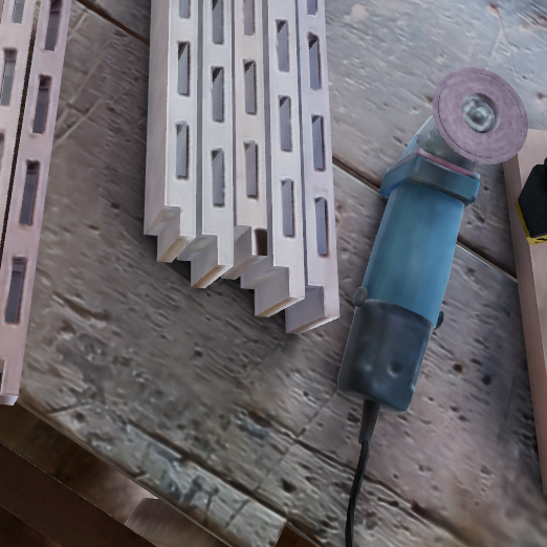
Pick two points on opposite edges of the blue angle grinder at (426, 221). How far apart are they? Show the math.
True size ≈ 28.3 cm
Edge pixels: (350, 398), (491, 72)
Size in the image = √((491 - 350)² + (398 - 72)²) = 355 px
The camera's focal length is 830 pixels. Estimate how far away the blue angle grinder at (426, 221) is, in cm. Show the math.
Distance = focal length × true size / size in the image = 830 × 28.3 / 355 = 66.2 cm
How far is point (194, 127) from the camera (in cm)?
62.3
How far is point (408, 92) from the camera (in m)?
0.770
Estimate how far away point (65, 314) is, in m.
0.635
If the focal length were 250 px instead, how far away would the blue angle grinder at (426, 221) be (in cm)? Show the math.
Distance = focal length × true size / size in the image = 250 × 28.3 / 355 = 19.9 cm
